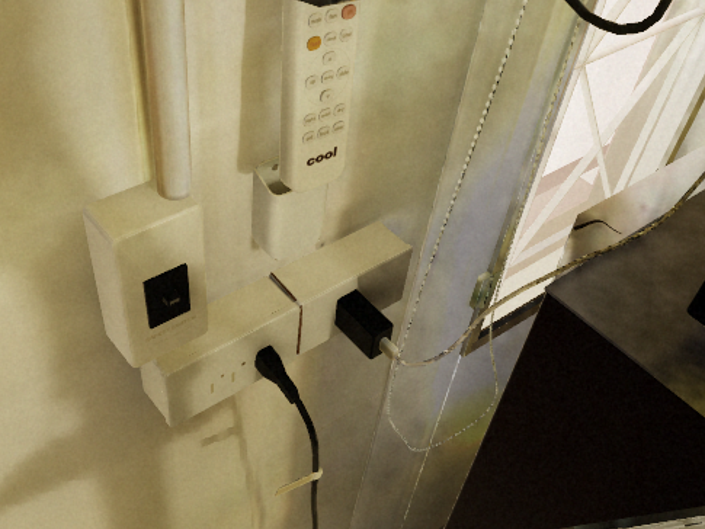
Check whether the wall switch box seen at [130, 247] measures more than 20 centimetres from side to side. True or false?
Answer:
False.
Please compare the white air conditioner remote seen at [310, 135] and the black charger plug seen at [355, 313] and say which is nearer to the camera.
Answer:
The white air conditioner remote.
